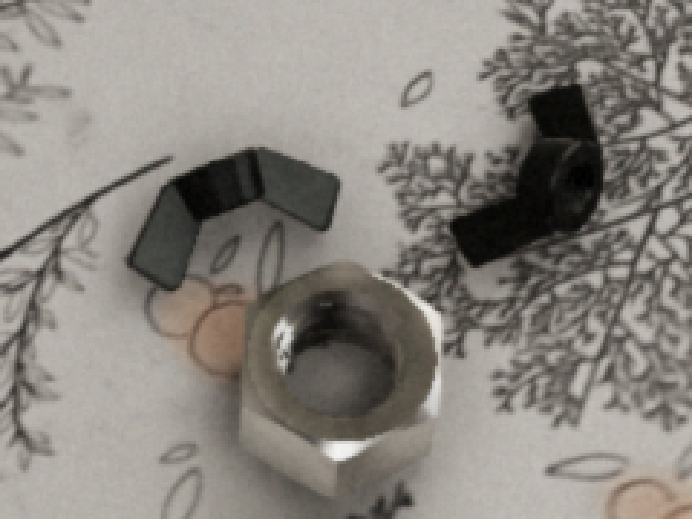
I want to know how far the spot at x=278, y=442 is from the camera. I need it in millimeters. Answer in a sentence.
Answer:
The camera is 513 millimeters from the spot at x=278, y=442.
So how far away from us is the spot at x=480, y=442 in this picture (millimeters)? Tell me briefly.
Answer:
Depth: 524 millimeters.
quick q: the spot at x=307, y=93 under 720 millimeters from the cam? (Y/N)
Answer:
Y
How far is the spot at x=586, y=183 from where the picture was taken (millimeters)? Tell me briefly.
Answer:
534 millimeters, roughly.
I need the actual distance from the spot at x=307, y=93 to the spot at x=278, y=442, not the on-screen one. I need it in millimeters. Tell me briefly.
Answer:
Estimated: 52 millimeters.
